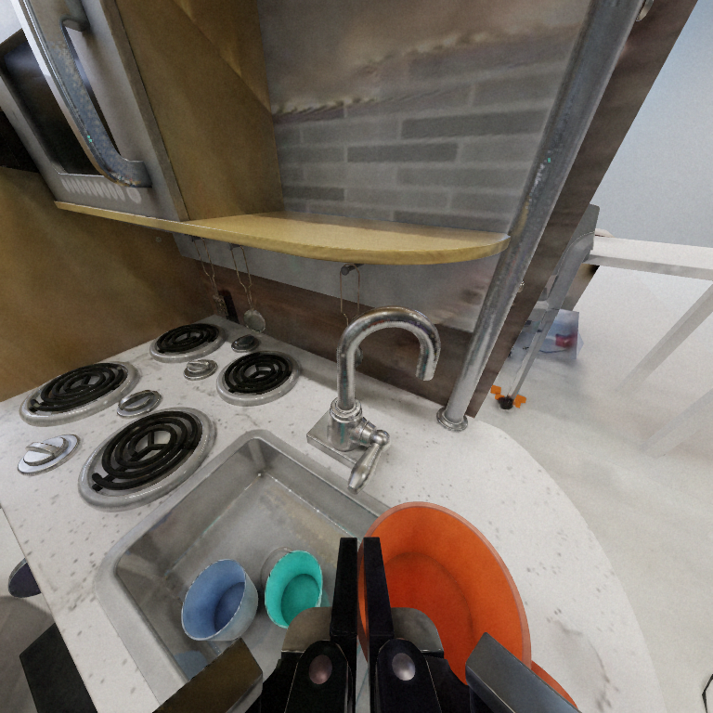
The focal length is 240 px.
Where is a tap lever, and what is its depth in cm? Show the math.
Position in the image: (356, 481)
Endpoints: (350, 492), (381, 429)
Apparent size = √((381 − 350)² + (492 − 429)²) = 70 px
Real size ≈ 7.1 cm
Depth = focal length × real size / apparent size = 240 × 7.1 / 70 = 24.3 cm
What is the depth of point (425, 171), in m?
0.21
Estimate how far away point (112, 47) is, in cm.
16.0
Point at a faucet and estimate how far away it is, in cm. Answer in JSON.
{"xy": [349, 356], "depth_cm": 22.0}
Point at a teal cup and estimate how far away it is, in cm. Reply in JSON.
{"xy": [287, 593], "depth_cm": 24.7}
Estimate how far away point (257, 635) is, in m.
0.23
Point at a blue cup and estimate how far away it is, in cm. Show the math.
Position in the image: (214, 589)
Endpoints: (183, 599), (257, 599)
Apparent size = 257 − 183 = 74 px
Real size ≈ 6.9 cm
Depth = focal length × real size / apparent size = 240 × 6.9 / 74 = 22.4 cm
